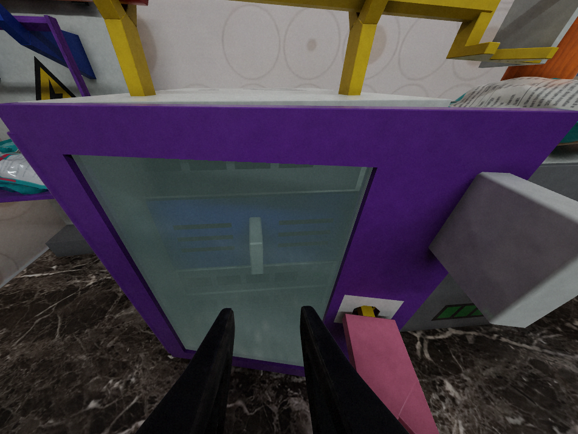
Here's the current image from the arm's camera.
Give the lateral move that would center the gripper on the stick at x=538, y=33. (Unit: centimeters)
Maybe 17.3 cm right.
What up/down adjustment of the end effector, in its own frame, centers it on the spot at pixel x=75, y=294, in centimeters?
It's 14.1 cm down.
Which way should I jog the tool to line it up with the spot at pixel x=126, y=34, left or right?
From what I can see, left.
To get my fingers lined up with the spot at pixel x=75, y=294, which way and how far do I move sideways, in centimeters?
For the spot at pixel x=75, y=294: 28.0 cm left.
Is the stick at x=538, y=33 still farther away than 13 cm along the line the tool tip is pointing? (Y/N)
N
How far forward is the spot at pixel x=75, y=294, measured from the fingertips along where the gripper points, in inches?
5.5 in.
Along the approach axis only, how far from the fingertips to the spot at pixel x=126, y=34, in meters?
0.064 m ahead.
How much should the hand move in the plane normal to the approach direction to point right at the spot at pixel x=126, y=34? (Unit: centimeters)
Move the gripper 7.1 cm left and 12.7 cm up.
